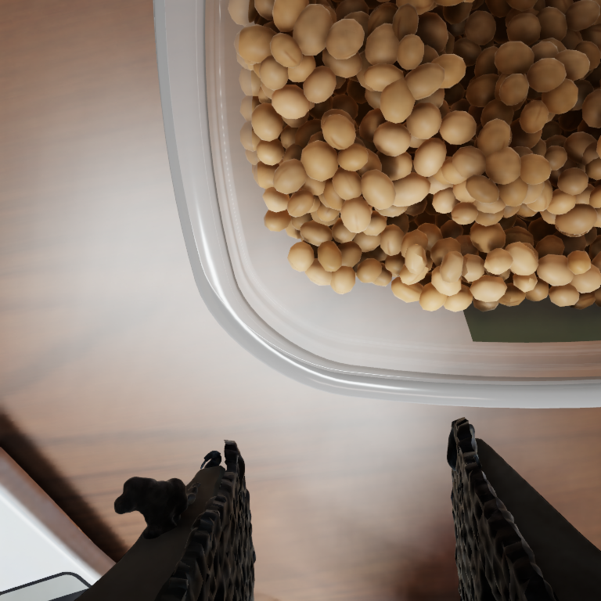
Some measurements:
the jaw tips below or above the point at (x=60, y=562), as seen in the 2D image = above
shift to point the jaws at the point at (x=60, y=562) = 4.4 inches to the left, then 5.7 inches down
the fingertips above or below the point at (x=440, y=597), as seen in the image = above
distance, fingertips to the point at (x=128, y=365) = 5.8 inches
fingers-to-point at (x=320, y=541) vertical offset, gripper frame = 6.1 inches down
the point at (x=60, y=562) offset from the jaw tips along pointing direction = 3.7 inches
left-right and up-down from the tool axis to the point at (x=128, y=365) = 3.0 inches to the left, then 2.2 inches down
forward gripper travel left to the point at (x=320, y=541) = 4.6 inches
